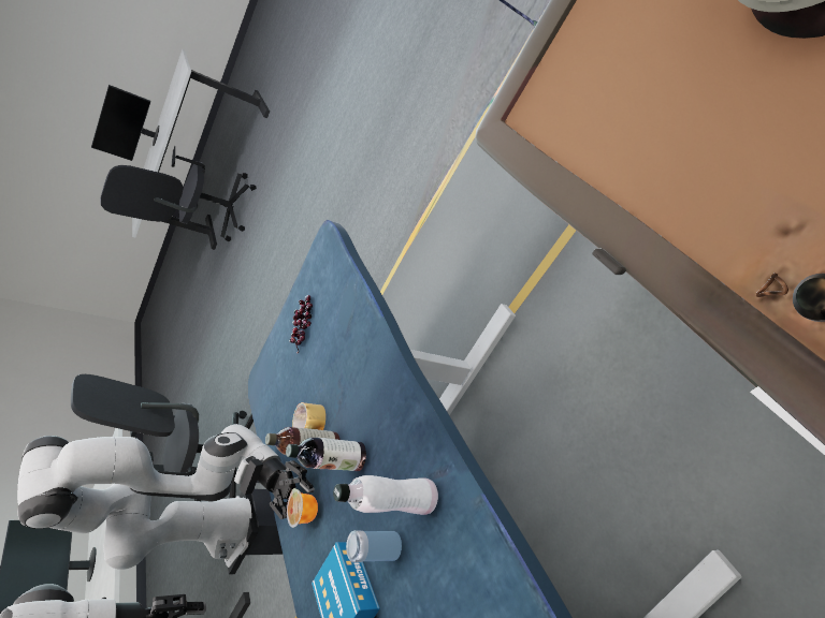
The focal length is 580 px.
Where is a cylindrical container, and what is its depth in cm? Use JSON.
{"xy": [379, 549], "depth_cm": 113.2}
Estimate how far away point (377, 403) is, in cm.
135.0
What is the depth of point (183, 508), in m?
1.691
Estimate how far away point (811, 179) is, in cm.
66.0
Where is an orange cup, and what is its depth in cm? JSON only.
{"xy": [307, 511], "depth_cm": 144.0}
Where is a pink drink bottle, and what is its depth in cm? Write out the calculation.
Location: (363, 497)
Edges: (392, 510), (393, 479)
Size in the image = √((393 - 392)² + (510 - 479)²) = 31 px
Real size ≈ 5.4 cm
Depth = focal length · real size / size in the image = 580 · 5.4 / 31 = 101.0 cm
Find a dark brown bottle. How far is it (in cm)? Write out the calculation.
Location: (328, 454)
Edges: (298, 452), (366, 456)
Size in the image = √((366 - 298)² + (456 - 452)²) = 68 px
Real size ≈ 15.8 cm
Depth = focal length · real size / size in the image = 580 · 15.8 / 68 = 134.8 cm
